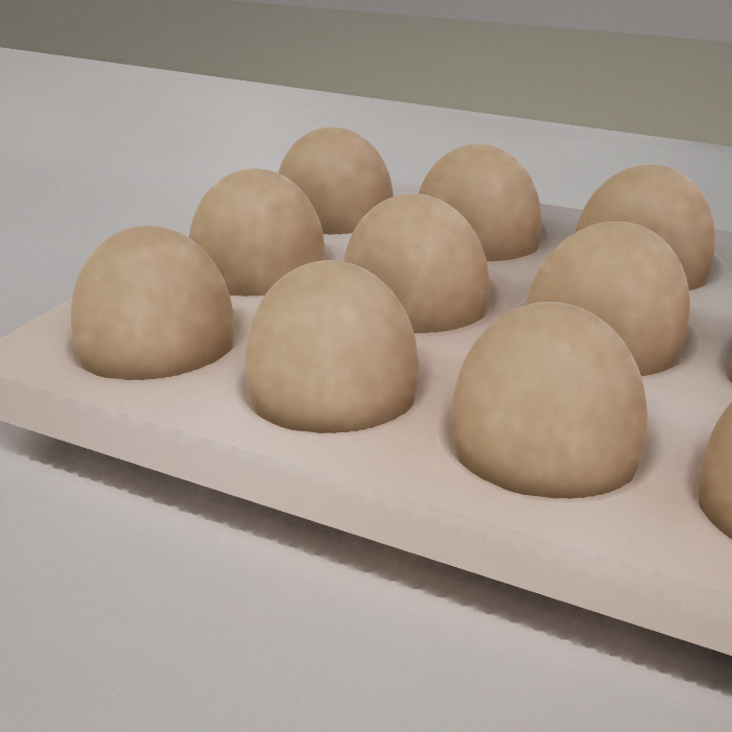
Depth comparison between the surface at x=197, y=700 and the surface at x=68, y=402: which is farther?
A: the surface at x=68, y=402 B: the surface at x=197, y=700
A
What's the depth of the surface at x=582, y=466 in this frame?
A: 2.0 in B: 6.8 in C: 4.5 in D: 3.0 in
B
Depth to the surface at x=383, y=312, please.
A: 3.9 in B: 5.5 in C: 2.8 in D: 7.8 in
D
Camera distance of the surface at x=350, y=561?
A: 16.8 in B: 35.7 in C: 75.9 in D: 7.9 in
D
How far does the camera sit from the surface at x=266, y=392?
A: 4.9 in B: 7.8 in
B
